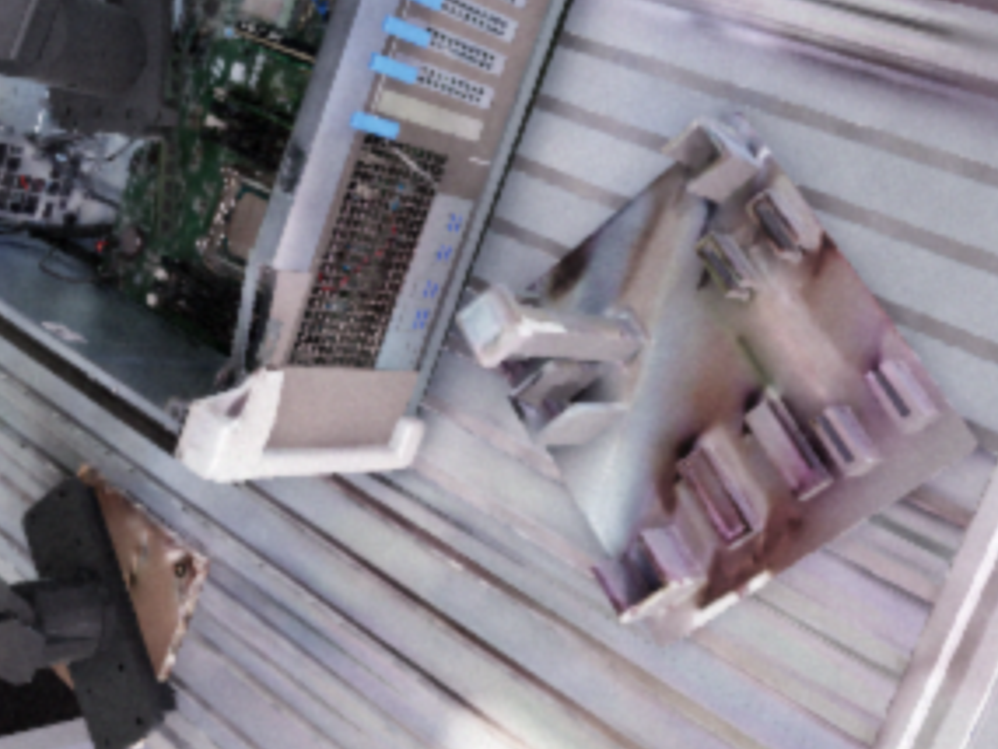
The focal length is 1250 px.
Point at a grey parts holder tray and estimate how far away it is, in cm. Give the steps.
Pixel: (740, 302)
Edges: (588, 235), (814, 552)
Span in the image = √((814 - 588)² + (552 - 235)²) = 389 px
Actual span ≈ 22.0 cm
Depth = focal length · actual span / span in the image = 1250 · 22.0 / 389 = 70.7 cm
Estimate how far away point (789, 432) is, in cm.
64.8
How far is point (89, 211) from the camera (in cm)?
98.2
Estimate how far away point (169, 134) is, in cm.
87.7
